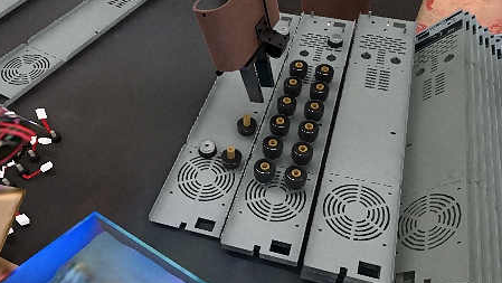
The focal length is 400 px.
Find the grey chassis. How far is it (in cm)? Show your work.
Position in the image: (223, 93)
Edges: (186, 142), (245, 164)
Span in pixels = √((245 − 186)² + (164 − 142)²) = 63 px
Real span ≈ 10.3 cm
Distance = focal length × real span ÷ span in pixels = 400 × 10.3 ÷ 63 = 65.4 cm
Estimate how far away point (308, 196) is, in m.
0.56
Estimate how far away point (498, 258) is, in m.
0.46
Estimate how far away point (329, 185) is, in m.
0.54
